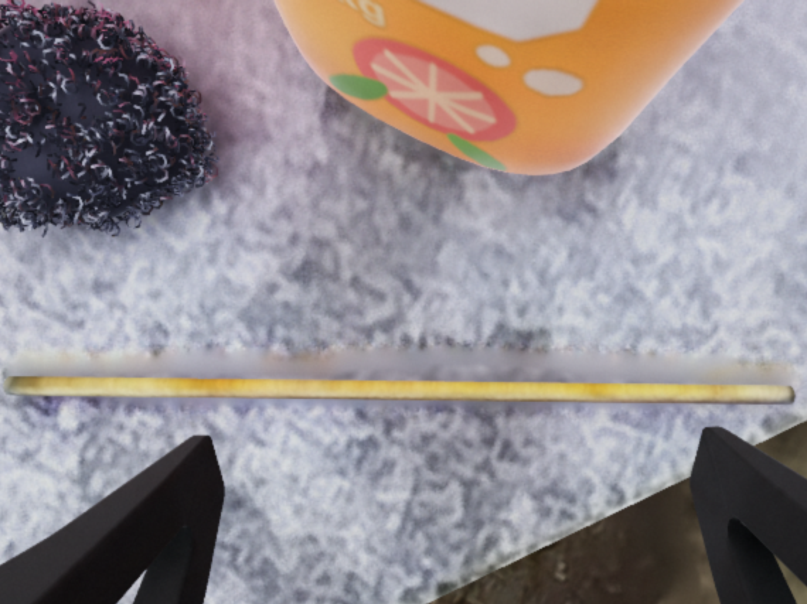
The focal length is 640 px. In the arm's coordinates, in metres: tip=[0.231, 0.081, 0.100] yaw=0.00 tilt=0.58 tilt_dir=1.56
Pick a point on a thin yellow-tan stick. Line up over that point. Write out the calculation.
Thin yellow-tan stick: pixel (275, 385)
Spot straight below the gripper: (448, 400)
Gap right in the image ≈ -0.052 m
Gap up in the image ≈ 0.006 m
Image right, in the arm's axes = (cos(yaw), sin(yaw)) = (cos(0.00), sin(0.00)) = (1.000, 0.000)
Image up, in the arm's axes = (-sin(yaw), cos(yaw)) = (0.000, 1.000)
Move = gap right * image right + gap up * image up = -0.052 * (1.000, 0.000) + 0.006 * (0.000, 1.000) = (-0.052, 0.006) m
Goal = tip + move = (0.231, 0.081) + (-0.052, 0.006) = (0.179, 0.087) m
Length of the move = sqrt((-0.052)^2 + 0.006^2) = 0.052 m
Lined up already (within 0.02 m)? 0.052 >= 0.02, so no
